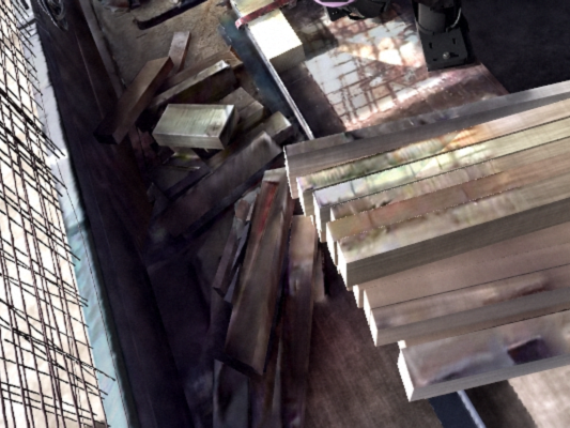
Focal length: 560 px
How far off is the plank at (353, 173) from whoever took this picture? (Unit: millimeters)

686mm

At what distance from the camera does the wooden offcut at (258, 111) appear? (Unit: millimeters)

973mm

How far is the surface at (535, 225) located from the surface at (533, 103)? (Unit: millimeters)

180mm

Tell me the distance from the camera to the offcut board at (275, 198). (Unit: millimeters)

883mm

